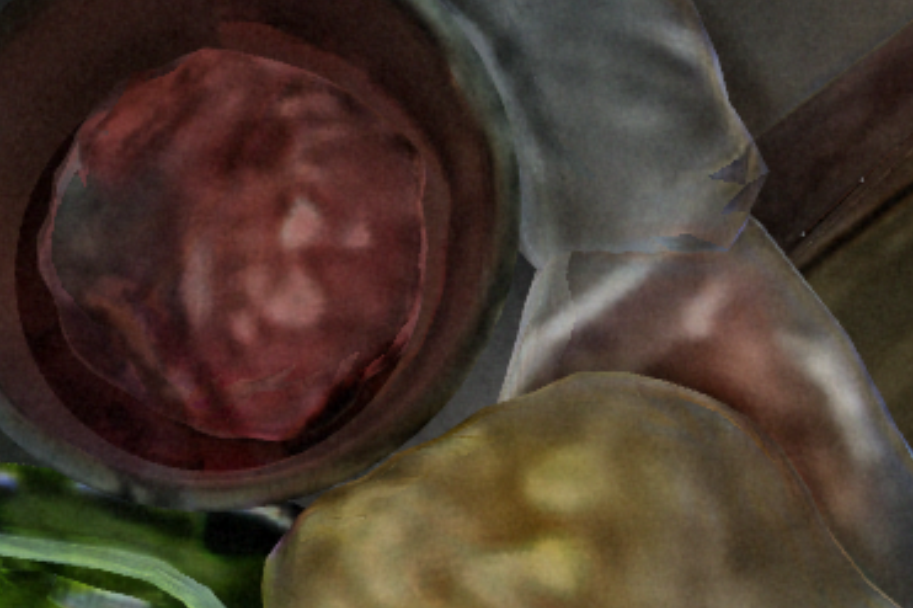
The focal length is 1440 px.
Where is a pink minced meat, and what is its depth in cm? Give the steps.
Location: (190, 198)
Edges: (51, 183), (420, 306)
Apparent span = √((420 − 51)² + (306 − 183)²) = 389 px
Real span ≈ 8.4 cm
Depth = focal length × real span / apparent span = 1440 × 8.4 / 389 = 31.1 cm
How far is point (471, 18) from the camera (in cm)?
29.0
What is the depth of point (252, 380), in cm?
29.9
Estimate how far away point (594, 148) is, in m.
0.285
